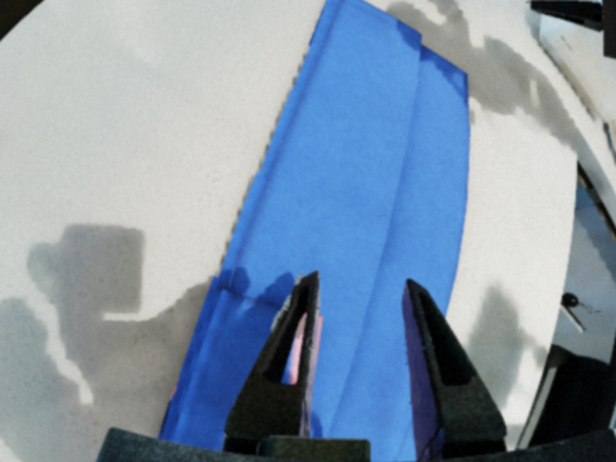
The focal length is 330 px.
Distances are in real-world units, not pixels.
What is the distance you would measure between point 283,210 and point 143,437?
0.150 m

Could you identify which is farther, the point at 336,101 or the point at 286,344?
the point at 336,101

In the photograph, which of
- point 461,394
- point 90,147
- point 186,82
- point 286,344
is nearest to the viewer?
point 461,394

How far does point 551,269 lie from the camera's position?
29.5 centimetres

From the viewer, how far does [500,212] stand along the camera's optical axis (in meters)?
0.273

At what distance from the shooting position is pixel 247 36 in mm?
215

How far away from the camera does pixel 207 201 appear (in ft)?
0.611

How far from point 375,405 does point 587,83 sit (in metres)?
0.624

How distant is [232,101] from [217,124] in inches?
0.77

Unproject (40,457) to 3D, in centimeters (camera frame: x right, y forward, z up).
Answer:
(-16.8, 11.9, -12.6)

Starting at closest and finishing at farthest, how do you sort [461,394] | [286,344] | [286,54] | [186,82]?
1. [461,394]
2. [286,344]
3. [186,82]
4. [286,54]

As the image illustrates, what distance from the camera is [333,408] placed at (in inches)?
6.90

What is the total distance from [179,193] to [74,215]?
66 mm

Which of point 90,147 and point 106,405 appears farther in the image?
point 90,147

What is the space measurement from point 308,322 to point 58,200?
167mm

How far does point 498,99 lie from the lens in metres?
0.311

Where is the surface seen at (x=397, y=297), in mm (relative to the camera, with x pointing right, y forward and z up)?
(60, 212, -44)

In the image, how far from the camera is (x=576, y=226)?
23.90 inches

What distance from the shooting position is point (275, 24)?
0.225m

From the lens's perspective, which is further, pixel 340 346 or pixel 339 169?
pixel 339 169

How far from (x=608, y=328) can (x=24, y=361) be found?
1.524 m

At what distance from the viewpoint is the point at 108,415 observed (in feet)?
0.468

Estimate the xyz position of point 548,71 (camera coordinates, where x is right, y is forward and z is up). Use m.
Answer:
(0.382, 0.397, 0.280)
